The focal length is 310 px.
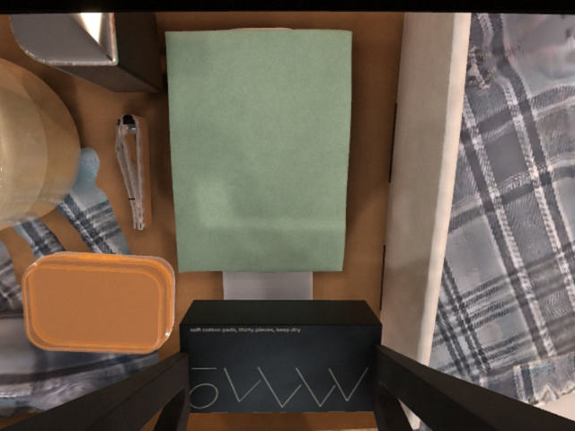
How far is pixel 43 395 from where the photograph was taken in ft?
0.433

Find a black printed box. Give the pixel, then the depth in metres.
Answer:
(253, 341), 0.104 metres

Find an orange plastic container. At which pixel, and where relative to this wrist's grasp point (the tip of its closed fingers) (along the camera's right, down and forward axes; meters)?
[116,304], offset (-0.073, -0.014, 0.020)

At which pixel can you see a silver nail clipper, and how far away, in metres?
[141,202], 0.137 metres

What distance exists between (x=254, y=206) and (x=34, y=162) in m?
0.083

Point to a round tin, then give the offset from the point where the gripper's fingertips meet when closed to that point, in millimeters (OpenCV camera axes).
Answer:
(57, 139), offset (-91, -85, 9)

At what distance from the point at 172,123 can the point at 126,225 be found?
6.3cm

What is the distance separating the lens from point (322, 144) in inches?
4.88

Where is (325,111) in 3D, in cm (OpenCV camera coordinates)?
(1.5, -4.1, 12.1)

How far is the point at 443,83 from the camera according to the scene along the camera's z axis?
0.109 metres

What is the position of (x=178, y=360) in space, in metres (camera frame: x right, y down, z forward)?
(-0.034, 0.045, 0.094)

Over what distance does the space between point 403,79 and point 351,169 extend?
4.4cm

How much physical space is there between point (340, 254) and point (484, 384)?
0.129m

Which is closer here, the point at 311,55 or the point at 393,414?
the point at 393,414

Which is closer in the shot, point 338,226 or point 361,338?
point 361,338

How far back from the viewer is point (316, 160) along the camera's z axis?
12.5 cm

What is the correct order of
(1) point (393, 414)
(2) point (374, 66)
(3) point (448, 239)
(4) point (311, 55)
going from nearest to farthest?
(1) point (393, 414)
(4) point (311, 55)
(2) point (374, 66)
(3) point (448, 239)

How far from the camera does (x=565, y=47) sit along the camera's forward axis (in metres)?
0.145

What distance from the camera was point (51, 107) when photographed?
0.407 ft

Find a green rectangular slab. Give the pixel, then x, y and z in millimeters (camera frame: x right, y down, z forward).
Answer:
[292, 151], at (2, -26, 124)

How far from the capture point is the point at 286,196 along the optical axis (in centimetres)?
12.7

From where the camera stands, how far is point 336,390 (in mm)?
108
